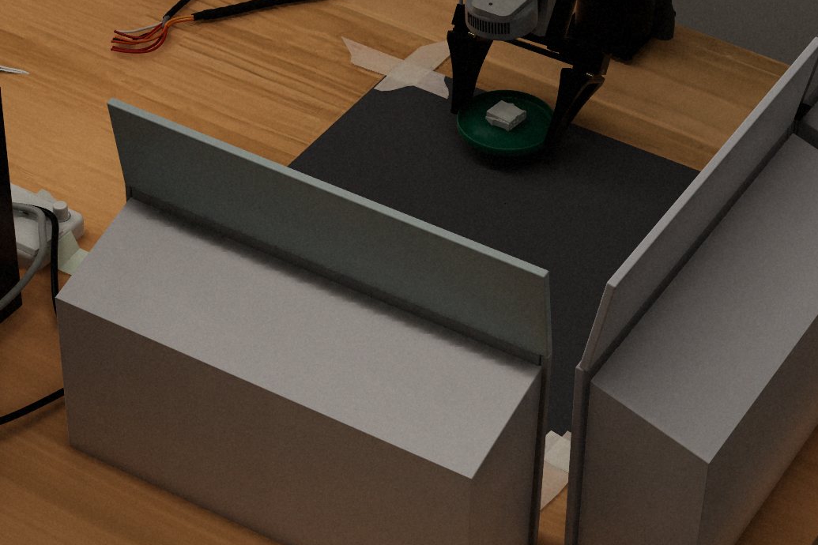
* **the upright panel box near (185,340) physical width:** 0.4m
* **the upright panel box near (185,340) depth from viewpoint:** 1.8m
